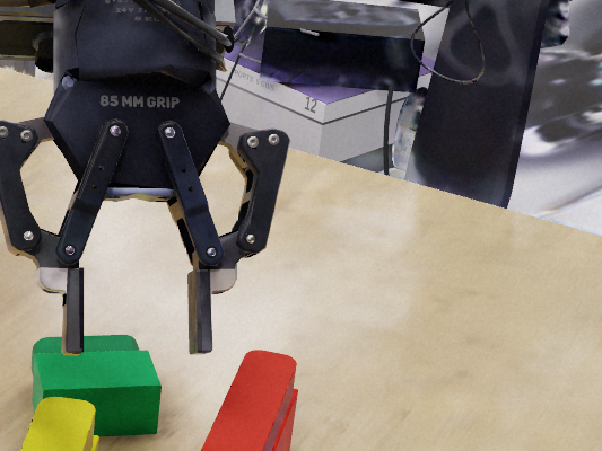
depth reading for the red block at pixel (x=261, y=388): 32.1 inches
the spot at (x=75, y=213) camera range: 27.9 inches
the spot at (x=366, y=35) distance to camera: 51.9 inches
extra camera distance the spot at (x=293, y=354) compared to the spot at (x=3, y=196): 10.4 inches
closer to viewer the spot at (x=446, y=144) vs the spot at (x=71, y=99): The spot at (x=71, y=99)
